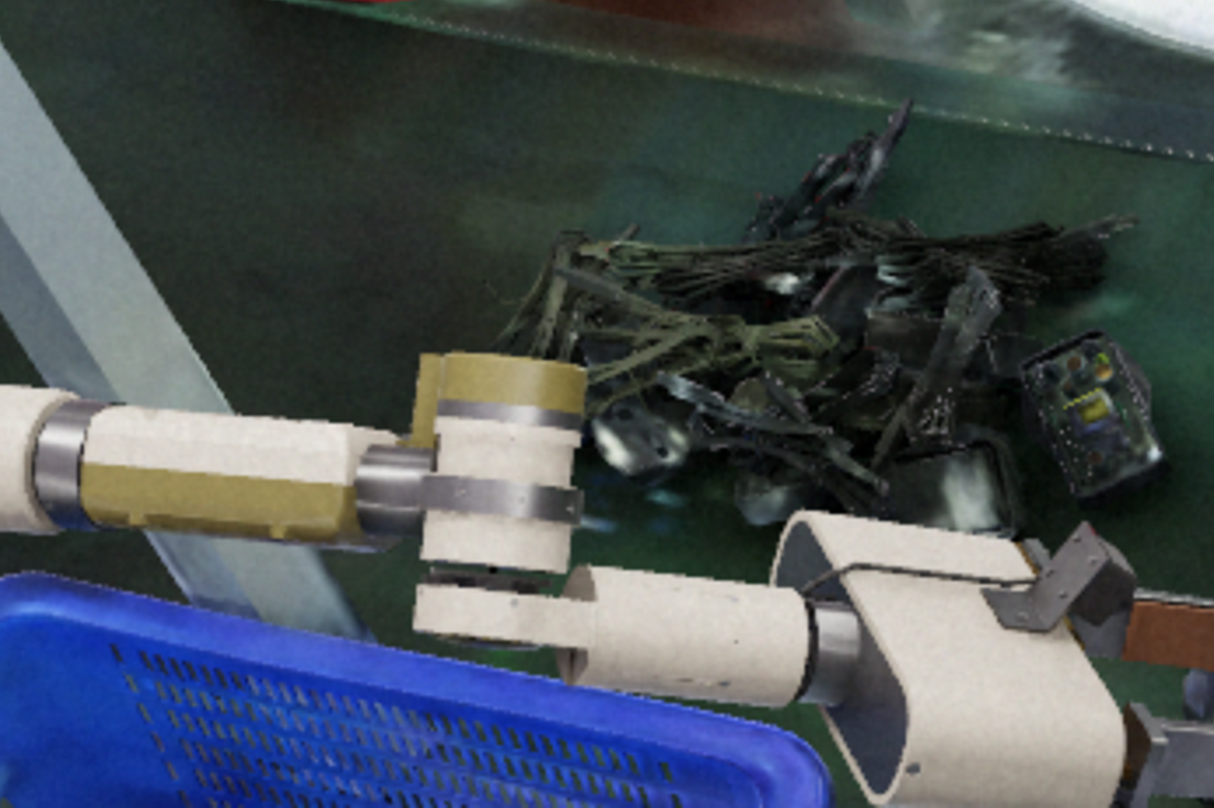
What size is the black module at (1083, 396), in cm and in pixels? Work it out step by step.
Actual size ≈ 7.8 cm
Edges: (1058, 342), (1129, 495)
Size in the image = √((1129 - 1058)² + (495 - 342)²) = 169 px
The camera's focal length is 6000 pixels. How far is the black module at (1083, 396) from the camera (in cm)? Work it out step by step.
Depth = focal length × actual size / size in the image = 6000 × 7.8 / 169 = 276.9 cm
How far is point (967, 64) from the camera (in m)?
2.859
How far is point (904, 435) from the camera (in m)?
2.691
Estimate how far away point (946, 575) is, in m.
2.143
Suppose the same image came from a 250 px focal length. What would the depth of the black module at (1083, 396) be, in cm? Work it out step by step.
Depth = focal length × actual size / size in the image = 250 × 7.8 / 169 = 11.5 cm
